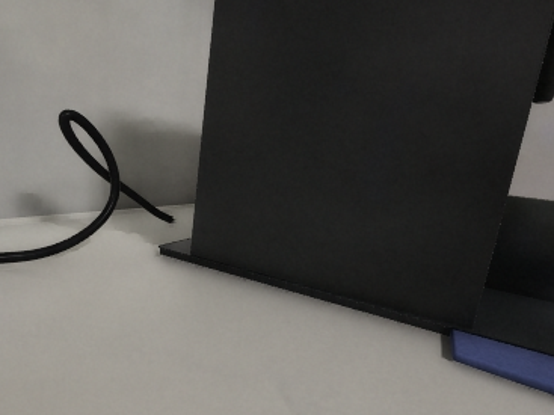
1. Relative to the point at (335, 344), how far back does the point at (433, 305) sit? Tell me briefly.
The point at (433, 305) sits 30 millimeters further back.
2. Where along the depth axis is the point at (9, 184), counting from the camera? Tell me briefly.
Roughly 316 millimeters.
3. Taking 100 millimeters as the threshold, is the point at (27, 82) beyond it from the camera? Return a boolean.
true
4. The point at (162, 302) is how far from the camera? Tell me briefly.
Roughly 198 millimeters from the viewpoint.
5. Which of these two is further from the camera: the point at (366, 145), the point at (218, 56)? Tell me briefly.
the point at (218, 56)
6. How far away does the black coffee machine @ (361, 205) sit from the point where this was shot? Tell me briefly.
220 millimeters or so.
